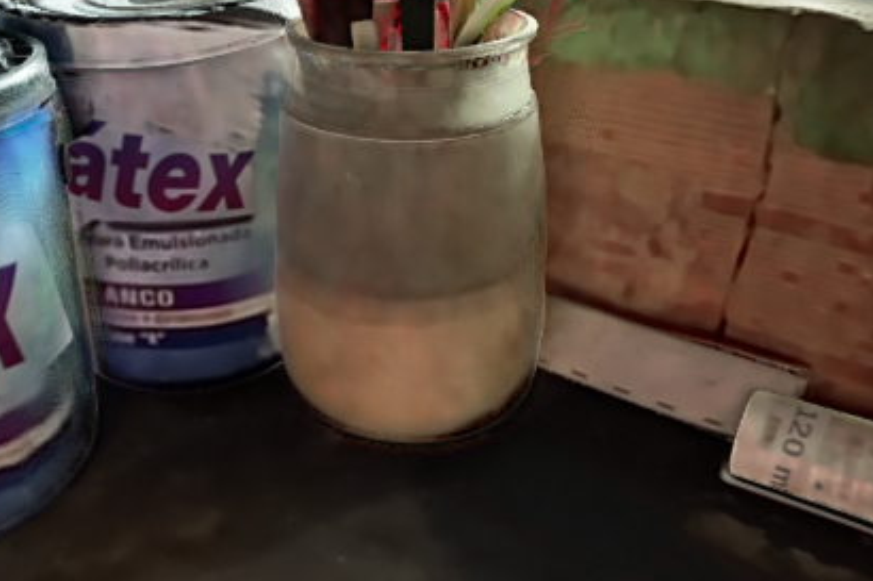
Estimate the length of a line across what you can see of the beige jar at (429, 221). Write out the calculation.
Actual size ≈ 12.3 cm
Endpoints: (277, 221), (546, 221)
Size in pixels = 546 - 277 = 269 px
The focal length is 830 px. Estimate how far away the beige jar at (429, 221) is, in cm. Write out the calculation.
Depth = focal length × actual size / size in pixels = 830 × 12.3 / 269 = 38.0 cm
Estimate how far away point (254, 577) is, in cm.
35.3
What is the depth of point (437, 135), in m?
0.33
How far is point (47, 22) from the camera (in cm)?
36.8
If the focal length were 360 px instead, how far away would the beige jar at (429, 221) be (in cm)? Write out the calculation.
Depth = focal length × actual size / size in pixels = 360 × 12.3 / 269 = 16.5 cm
